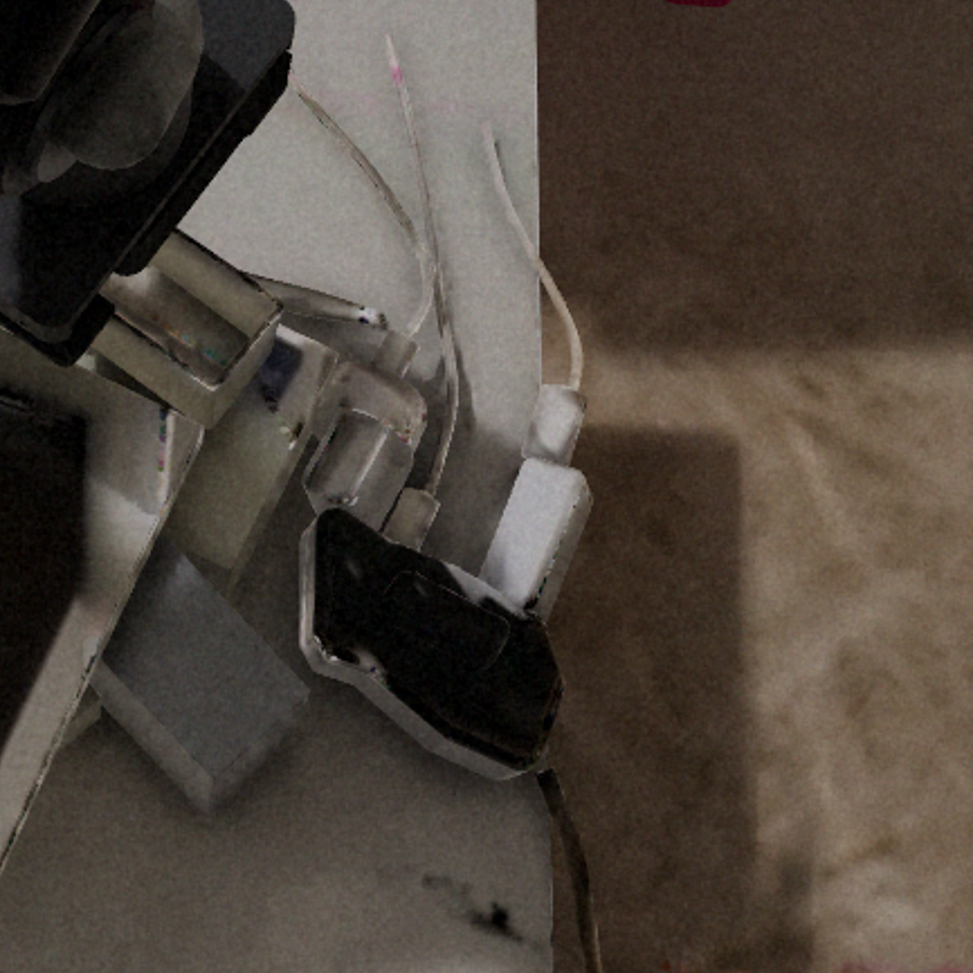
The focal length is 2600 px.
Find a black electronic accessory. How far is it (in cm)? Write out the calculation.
Position in the image: (508, 688)
Opposite edges: (299, 573), (552, 723)
Apparent size = sqrt((552 - 299)**2 + (723 - 573)**2) = 294 px
Physical size ~ 8.8 cm
Depth = focal length * physical size / apparent size = 2600 * 8.8 / 294 = 77.8 cm
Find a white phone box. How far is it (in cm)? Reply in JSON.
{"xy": [16, 475], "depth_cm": 69.6}
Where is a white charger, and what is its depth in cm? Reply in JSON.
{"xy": [544, 473], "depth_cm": 77.9}
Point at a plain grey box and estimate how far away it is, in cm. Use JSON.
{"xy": [169, 702], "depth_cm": 70.9}
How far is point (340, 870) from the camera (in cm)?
79.2
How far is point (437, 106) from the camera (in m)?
0.831
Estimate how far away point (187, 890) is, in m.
0.785
